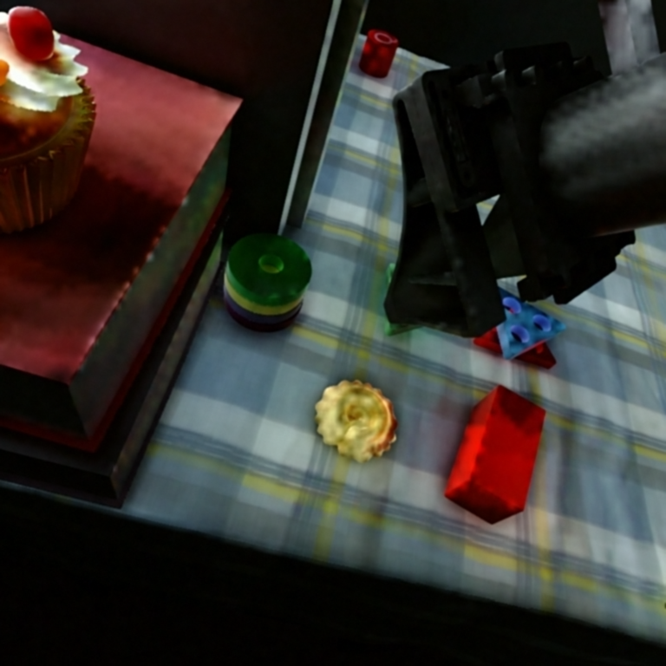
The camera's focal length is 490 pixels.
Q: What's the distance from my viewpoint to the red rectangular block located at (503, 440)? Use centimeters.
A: 24.2
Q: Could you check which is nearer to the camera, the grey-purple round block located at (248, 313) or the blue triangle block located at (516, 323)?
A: grey-purple round block
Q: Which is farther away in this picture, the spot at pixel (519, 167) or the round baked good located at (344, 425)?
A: round baked good located at (344, 425)
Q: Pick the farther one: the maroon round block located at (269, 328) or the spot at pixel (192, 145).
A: maroon round block located at (269, 328)
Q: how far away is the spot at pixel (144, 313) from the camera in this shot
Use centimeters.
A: 18.8
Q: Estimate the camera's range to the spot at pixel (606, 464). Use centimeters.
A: 28.4
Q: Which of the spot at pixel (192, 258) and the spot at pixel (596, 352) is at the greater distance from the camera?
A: spot at pixel (596, 352)
